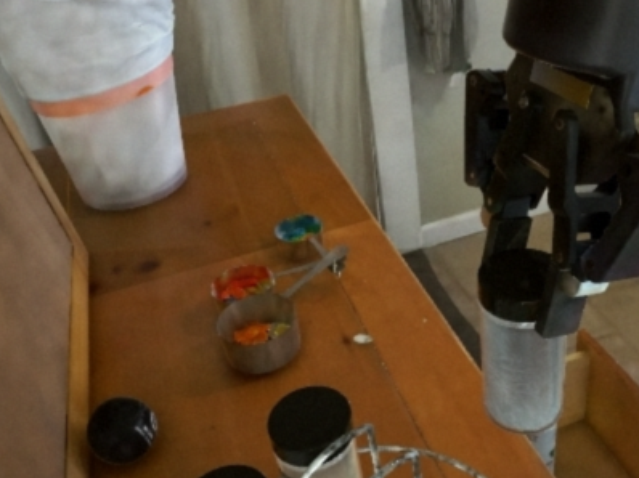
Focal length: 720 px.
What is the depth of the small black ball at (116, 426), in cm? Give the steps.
Physical span ≈ 5.9 cm
Opposite edges: (97, 407), (144, 453)
Span in pixels = √((144 − 97)² + (453 − 407)²) = 66 px
Depth = focal length × physical span ÷ span in pixels = 720 × 5.9 ÷ 66 = 64.4 cm
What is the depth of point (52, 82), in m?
0.918
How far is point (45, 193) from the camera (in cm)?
85.2
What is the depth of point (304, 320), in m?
0.799
